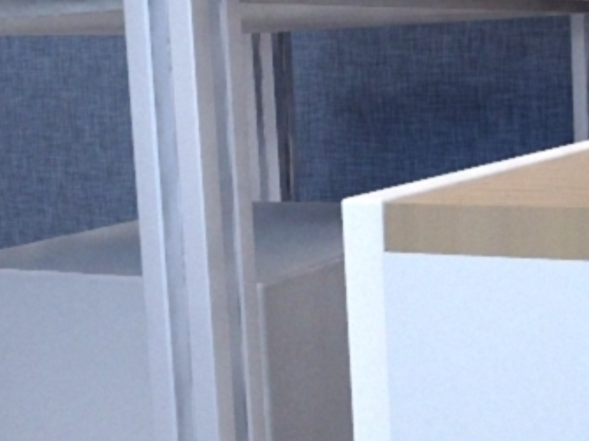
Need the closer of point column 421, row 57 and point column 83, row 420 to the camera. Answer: point column 83, row 420
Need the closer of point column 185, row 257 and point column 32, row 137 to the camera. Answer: point column 185, row 257
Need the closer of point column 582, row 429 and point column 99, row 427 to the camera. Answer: point column 582, row 429
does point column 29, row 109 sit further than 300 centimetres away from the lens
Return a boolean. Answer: false
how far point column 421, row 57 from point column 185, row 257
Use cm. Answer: approximately 81.3 centimetres
